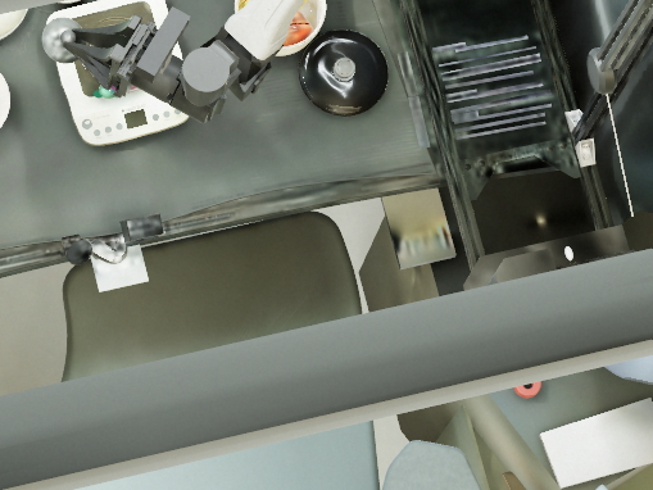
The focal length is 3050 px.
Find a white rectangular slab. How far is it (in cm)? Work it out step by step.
Pixel: (613, 444)
Edges: (594, 415), (613, 473)
Span in pixels = sqrt((613 - 594)**2 + (473 - 415)**2) = 61 px
Actual span ~ 7.9 cm
Depth = focal length * actual span / span in pixels = 3050 * 7.9 / 61 = 395.0 cm
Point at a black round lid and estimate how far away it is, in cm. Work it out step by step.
Pixel: (347, 57)
Edges: (298, 73), (388, 73)
Span in pixels = 388 - 298 = 90 px
Actual span ~ 11.6 cm
Depth = focal length * actual span / span in pixels = 3050 * 11.6 / 90 = 393.1 cm
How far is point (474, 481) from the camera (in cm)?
396.6
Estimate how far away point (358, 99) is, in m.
3.92
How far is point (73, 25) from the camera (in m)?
3.81
